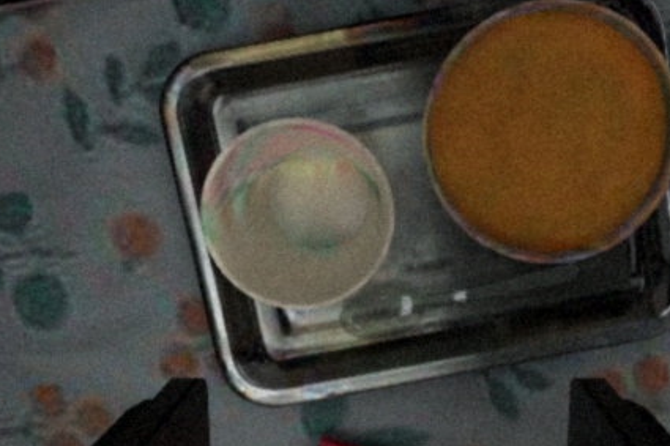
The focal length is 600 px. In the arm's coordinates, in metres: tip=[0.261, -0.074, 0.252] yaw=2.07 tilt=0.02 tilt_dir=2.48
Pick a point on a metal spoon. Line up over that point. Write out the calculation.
Metal spoon: at (393, 320)
Where the gripper would land: (387, 260)
Offset right in the image ≈ 0.004 m
Offset up in the image ≈ -0.033 m
Image right, in the arm's axes = (cos(yaw), sin(yaw)) = (cos(2.07), sin(2.07)) = (-0.479, 0.878)
Image up, in the arm's axes = (-sin(yaw), cos(yaw)) = (-0.878, -0.479)
Move = offset right × image right + offset up × image up = 0.004 × (-0.479, 0.878) + (-0.033) × (-0.878, -0.479) = (0.027, 0.019) m
Target = tip + move = (0.261, -0.074) + (0.027, 0.019) = (0.288, -0.055) m
Length of the move = √(0.027² + 0.019²) = 0.033 m
Lined up before moving (within 0.02 m)? 0.033 ≥ 0.02, so no
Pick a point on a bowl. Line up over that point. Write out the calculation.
Bowl: at (632, 224)
Where the gripper would land: (387, 260)
Offset right in the image ≈ 0.113 m
Offset up in the image ≈ 0.027 m
Image right, in the arm's axes = (cos(yaw), sin(yaw)) = (cos(2.07), sin(2.07)) = (-0.479, 0.878)
Image up, in the arm's axes = (-sin(yaw), cos(yaw)) = (-0.878, -0.479)
Move = offset right × image right + offset up × image up = 0.113 × (-0.479, 0.878) + 0.027 × (-0.878, -0.479) = (-0.078, 0.086) m
Target = tip + move = (0.261, -0.074) + (-0.078, 0.086) = (0.183, 0.012) m
Length of the move = √((-0.078)² + 0.086²) = 0.116 m
Lined up before moving (within 0.02 m)? 0.116 ≥ 0.02, so no
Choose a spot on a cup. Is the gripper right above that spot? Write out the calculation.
Cup: at (276, 218)
Where the gripper would land: (387, 260)
Offset right in the image ≈ -0.058 m
Offset up in the image ≈ 0.024 m
Image right, in the arm's axes = (cos(yaw), sin(yaw)) = (cos(2.07), sin(2.07)) = (-0.479, 0.878)
Image up, in the arm's axes = (-sin(yaw), cos(yaw)) = (-0.878, -0.479)
Move = offset right × image right + offset up × image up = -0.058 × (-0.479, 0.878) + 0.024 × (-0.878, -0.479) = (0.007, -0.062) m
Target = tip + move = (0.261, -0.074) + (0.007, -0.062) = (0.268, -0.136) m
Length of the move = √(0.007² + (-0.062)²) = 0.062 m
Lined up (within 0.02 m)? 0.062 ≥ 0.02, so no
